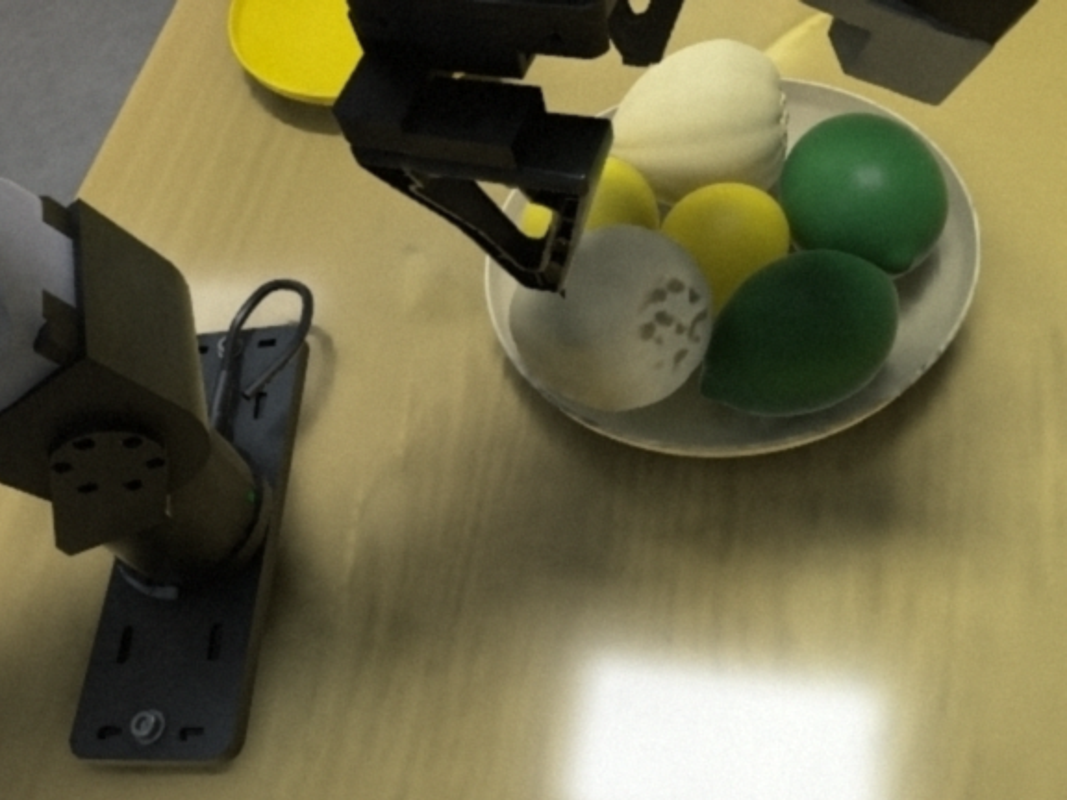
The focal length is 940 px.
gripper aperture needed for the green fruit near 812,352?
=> about 61 millimeters
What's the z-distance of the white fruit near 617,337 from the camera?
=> about 324 millimeters
